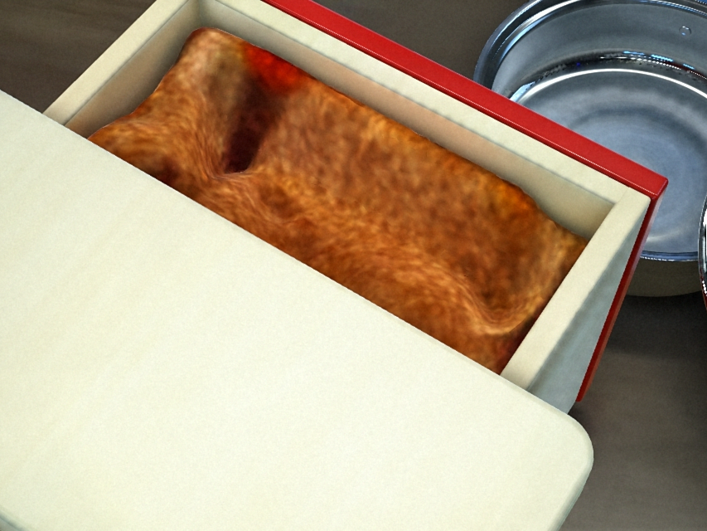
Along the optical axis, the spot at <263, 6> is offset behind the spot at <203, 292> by 5.5 cm.
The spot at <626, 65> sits 40.8 cm from the camera.
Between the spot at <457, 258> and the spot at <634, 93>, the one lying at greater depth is the spot at <634, 93>.
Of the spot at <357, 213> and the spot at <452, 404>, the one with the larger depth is the spot at <357, 213>.
